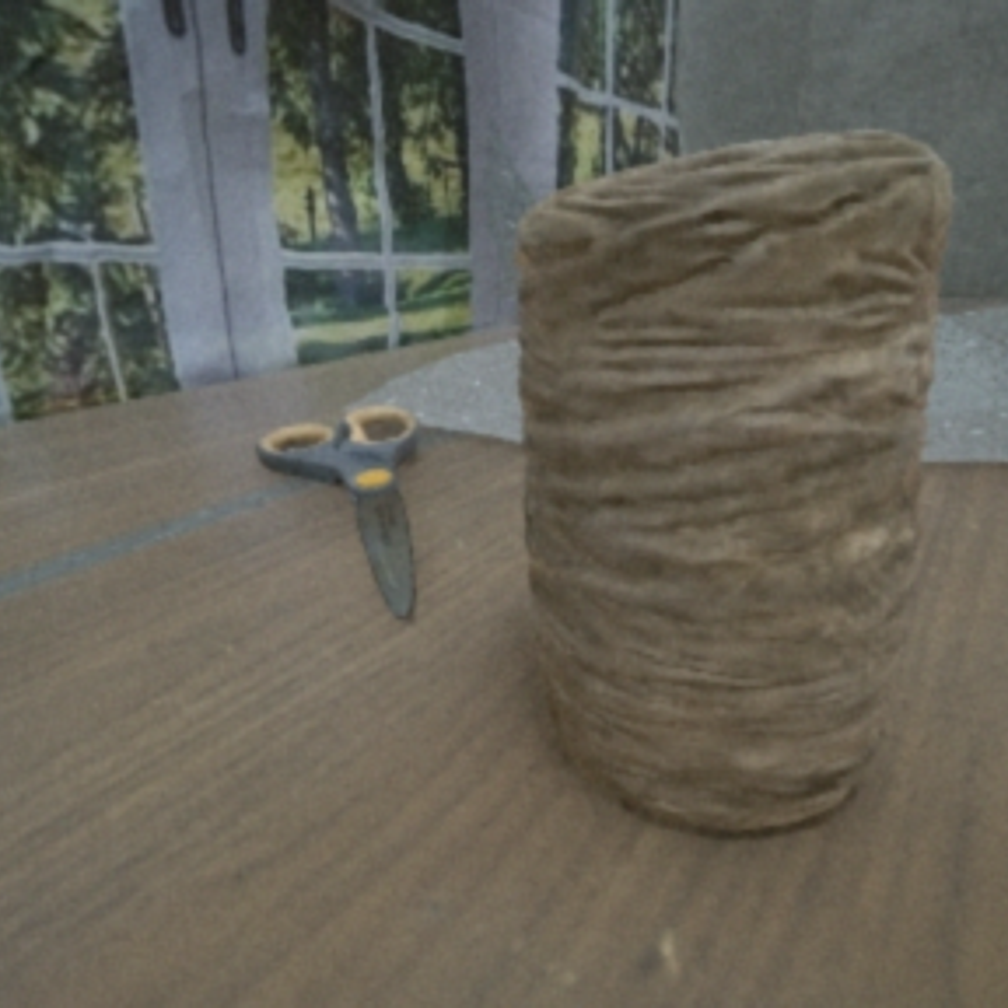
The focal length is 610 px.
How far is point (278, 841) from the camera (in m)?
0.112
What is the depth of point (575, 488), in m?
0.094
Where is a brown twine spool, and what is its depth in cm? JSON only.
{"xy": [789, 365], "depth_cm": 7.5}
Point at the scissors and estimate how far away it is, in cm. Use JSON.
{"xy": [344, 453], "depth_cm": 28.4}
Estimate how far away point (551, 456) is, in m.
0.097
